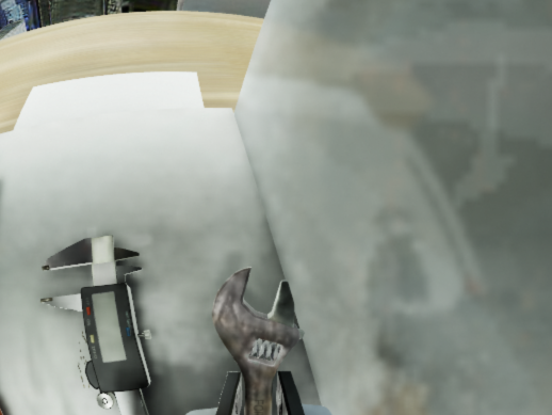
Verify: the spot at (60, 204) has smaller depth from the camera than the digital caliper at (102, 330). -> no
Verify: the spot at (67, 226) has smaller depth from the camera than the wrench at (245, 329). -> no
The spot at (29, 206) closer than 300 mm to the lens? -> yes
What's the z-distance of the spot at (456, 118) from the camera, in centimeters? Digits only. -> 6.4
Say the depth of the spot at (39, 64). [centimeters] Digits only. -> 22.2
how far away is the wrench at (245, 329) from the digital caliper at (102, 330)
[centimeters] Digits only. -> 8.1
